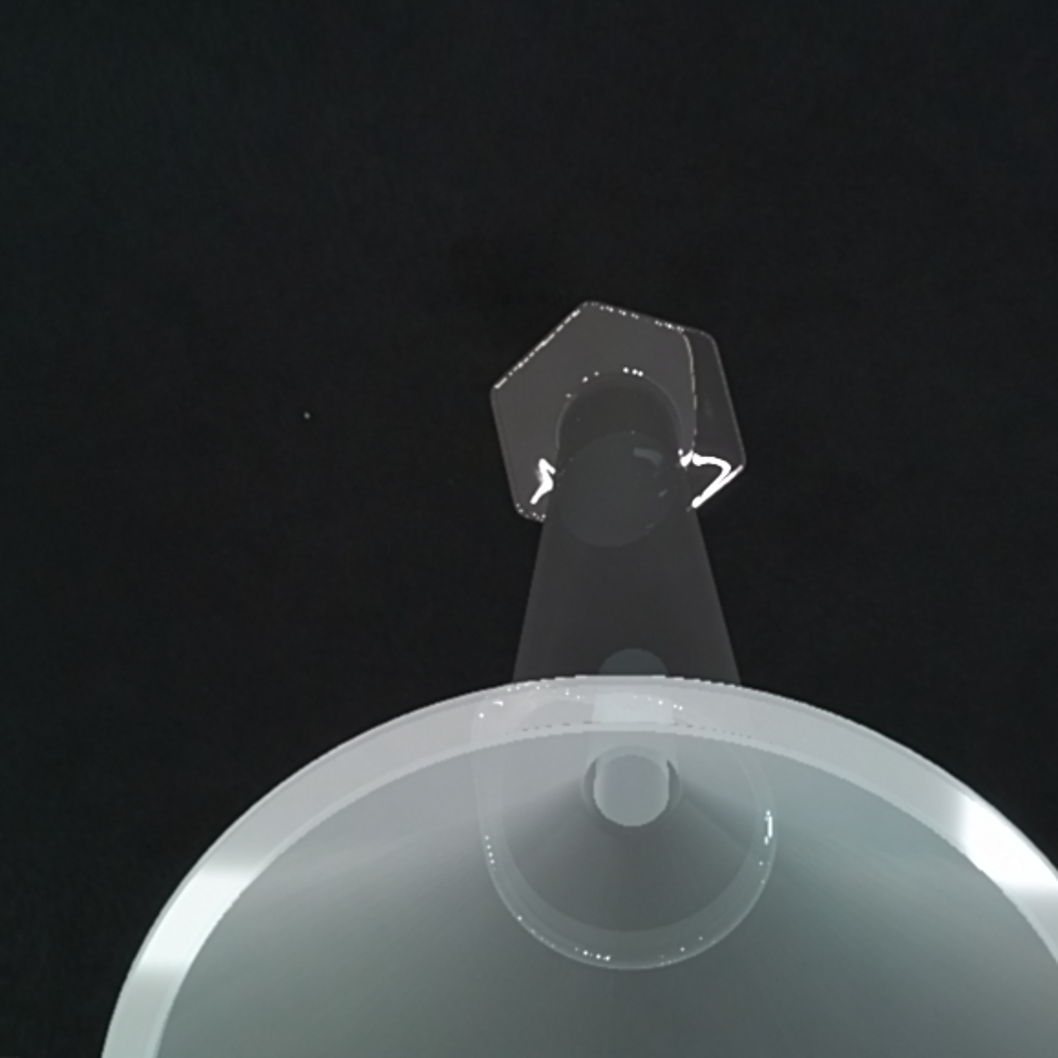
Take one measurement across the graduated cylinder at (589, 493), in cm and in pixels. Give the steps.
Physical size ~ 5.0 cm
Edge pixels: (511, 493), (714, 494)
Size in pixels = sqrt((714 - 511)**2 + (494 - 493)**2) = 203 px
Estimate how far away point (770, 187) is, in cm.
30.1
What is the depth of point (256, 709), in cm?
31.9
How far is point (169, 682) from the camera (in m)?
0.318
